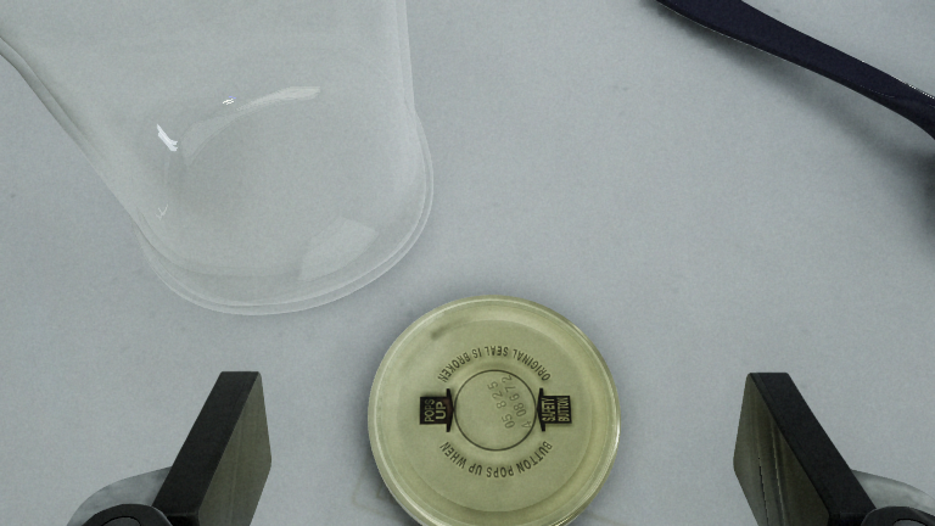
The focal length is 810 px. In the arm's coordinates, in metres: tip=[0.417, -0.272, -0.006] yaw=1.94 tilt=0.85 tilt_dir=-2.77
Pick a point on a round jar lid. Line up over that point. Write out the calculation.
Round jar lid: at (508, 449)
Where the gripper would land: (489, 441)
Gap right in the image ≈ 0.005 m
Gap up in the image ≈ -0.002 m
Image right, in the arm's axes = (cos(yaw), sin(yaw)) = (cos(1.94), sin(1.94)) = (-0.361, 0.933)
Image up, in the arm's axes = (-sin(yaw), cos(yaw)) = (-0.933, -0.361)
Move = gap right × image right + gap up × image up = 0.005 × (-0.361, 0.933) + (-0.002) × (-0.933, -0.361) = (0.000, 0.005) m
Target = tip + move = (0.417, -0.272) + (0.000, 0.005) = (0.417, -0.267) m
Length of the move = √(0.000² + 0.005²) = 0.005 m
Lined up to begin with (within 0.02 m)? 0.005 < 0.02, so yes
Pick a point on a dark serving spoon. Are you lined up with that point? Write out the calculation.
Dark serving spoon: at (920, 106)
Where the gripper would land: (489, 441)
Gap right in the image ≈ 0.128 m
Gap up in the image ≈ 0.098 m
Image right, in the arm's axes = (cos(yaw), sin(yaw)) = (cos(1.94), sin(1.94)) = (-0.361, 0.933)
Image up, in the arm's axes = (-sin(yaw), cos(yaw)) = (-0.933, -0.361)
Move = gap right × image right + gap up × image up = 0.128 × (-0.361, 0.933) + 0.098 × (-0.933, -0.361) = (-0.138, 0.084) m
Target = tip + move = (0.417, -0.272) + (-0.138, 0.084) = (0.279, -0.188) m
Length of the move = √((-0.138)² + 0.084²) = 0.162 m
Lined up (within 0.02 m)? 0.162 ≥ 0.02, so no
